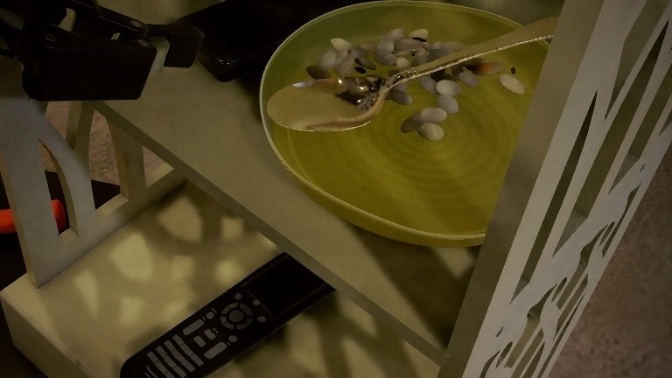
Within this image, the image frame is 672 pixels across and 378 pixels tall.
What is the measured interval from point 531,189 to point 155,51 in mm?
190

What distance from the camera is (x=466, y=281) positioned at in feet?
1.474

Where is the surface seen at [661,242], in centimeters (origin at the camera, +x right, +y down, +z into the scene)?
(55.2, 9.1, 152.8)

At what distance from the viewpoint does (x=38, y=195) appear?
0.722 m

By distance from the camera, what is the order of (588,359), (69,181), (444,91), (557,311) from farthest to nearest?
(588,359) → (69,181) → (557,311) → (444,91)

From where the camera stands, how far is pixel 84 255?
819mm

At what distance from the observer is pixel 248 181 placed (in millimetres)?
479

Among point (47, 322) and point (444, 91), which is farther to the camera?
point (47, 322)

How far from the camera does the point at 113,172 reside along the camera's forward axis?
154.3 centimetres

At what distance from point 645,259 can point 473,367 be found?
1.159 metres

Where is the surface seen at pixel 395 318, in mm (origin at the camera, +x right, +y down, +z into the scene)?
(28, 62, 431)

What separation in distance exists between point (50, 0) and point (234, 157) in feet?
0.422

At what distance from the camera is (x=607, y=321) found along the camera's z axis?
4.630 ft

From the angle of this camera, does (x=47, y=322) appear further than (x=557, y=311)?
Yes

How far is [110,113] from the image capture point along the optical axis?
0.510 m

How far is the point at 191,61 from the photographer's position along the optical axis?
1.544 ft

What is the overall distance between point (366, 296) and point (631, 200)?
219 mm
